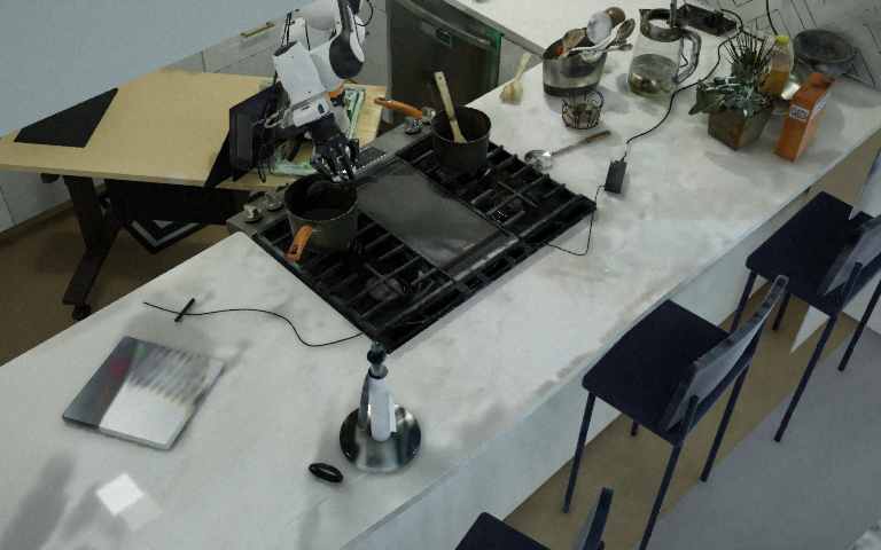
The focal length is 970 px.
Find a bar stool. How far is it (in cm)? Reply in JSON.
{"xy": [660, 348], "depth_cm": 266.6}
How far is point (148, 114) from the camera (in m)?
3.274
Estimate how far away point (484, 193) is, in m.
2.679
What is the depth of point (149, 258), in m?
3.810
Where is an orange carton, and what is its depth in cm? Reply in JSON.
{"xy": [810, 97], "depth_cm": 271.1}
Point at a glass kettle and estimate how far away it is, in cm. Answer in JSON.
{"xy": [663, 48], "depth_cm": 294.0}
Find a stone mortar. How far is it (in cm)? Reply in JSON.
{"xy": [829, 49], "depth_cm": 314.2}
